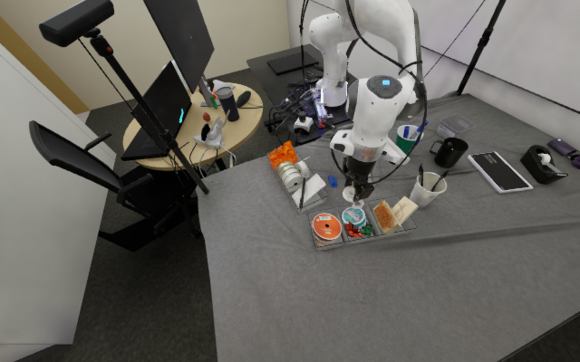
The camera's distance to the chair near [162, 190] comes out to 1300 millimetres.
Looking at the white rectangular block near [314, 182] and the spot at [184, 305], what sits nearer the lens is the white rectangular block near [314, 182].
Seen from the camera, the white cup near [420, 195] lies at a depth of 715 millimetres.
Along the camera's viewing axis, the spot at [327, 80] is 1036 millimetres out.
